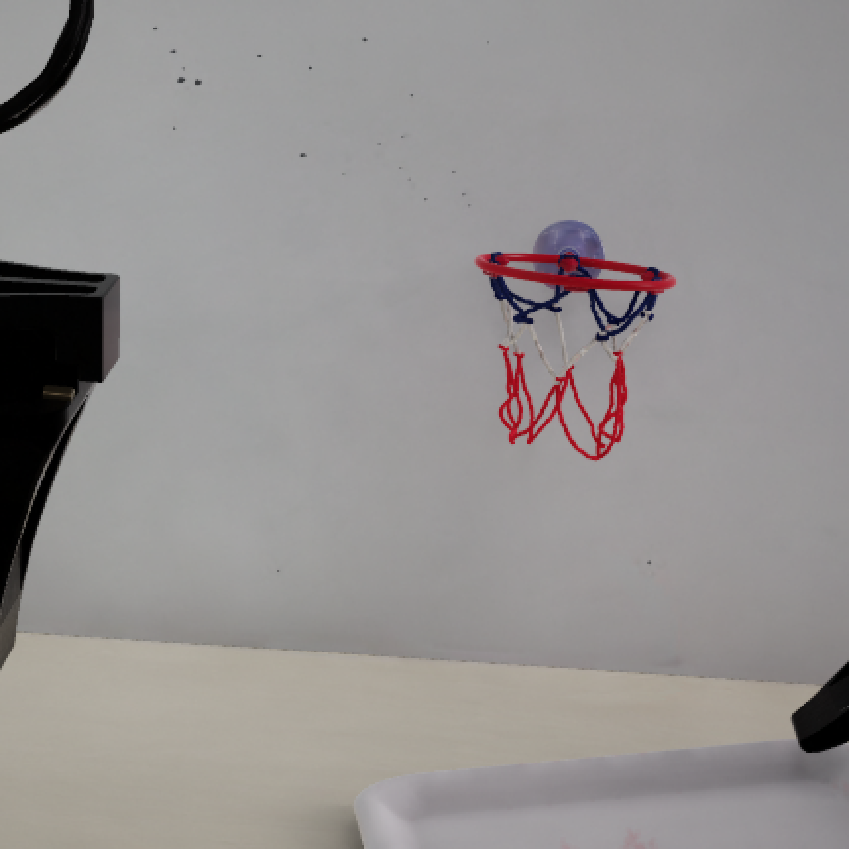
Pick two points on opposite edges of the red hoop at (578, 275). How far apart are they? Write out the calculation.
Physical span ≈ 9.9 cm
Edge pixels: (473, 262), (671, 288)
Apparent span = √((671 − 473)² + (288 − 262)²) = 200 px
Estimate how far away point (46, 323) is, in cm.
35.1
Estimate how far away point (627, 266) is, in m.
0.889
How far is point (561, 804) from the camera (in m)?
0.610
